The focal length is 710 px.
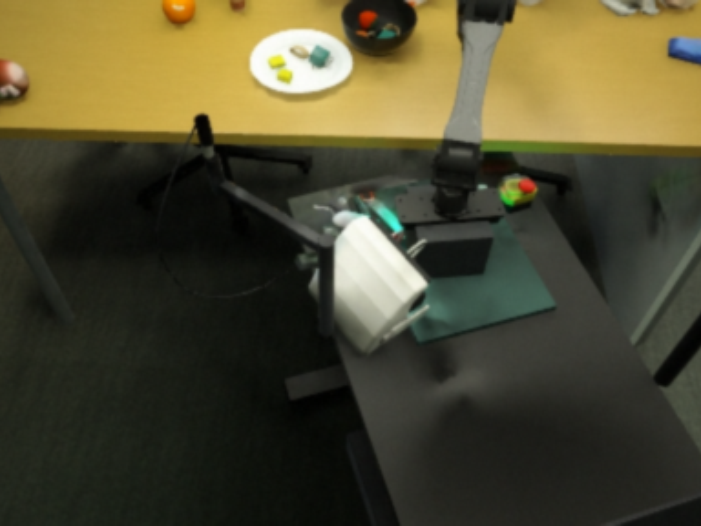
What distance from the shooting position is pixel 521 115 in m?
1.513

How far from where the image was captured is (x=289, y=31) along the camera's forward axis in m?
1.641

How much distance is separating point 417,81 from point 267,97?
0.331m

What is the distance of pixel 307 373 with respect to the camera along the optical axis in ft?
6.571

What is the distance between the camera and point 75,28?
65.61 inches

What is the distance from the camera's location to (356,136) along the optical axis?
4.809ft

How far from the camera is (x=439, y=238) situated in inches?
51.59

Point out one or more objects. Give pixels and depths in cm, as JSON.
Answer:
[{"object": "blue cloth", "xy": [700, 52], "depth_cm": 162.7}, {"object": "white plate", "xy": [303, 79], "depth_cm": 156.7}, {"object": "black bowl", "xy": [380, 46], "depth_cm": 157.4}]

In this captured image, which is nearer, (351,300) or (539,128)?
(351,300)

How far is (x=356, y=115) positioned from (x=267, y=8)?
43.9cm

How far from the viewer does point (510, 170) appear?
1.606 meters

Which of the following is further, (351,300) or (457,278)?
(457,278)

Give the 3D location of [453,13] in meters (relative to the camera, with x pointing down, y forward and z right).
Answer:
(-0.602, 1.729, 0.249)

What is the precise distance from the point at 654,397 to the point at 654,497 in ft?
0.608

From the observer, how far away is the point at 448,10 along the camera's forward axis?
1.738 m

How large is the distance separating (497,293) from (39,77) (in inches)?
42.80

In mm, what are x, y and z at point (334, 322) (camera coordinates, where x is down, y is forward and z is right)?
(110, 1323, -29)

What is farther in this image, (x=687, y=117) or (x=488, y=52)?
(x=687, y=117)
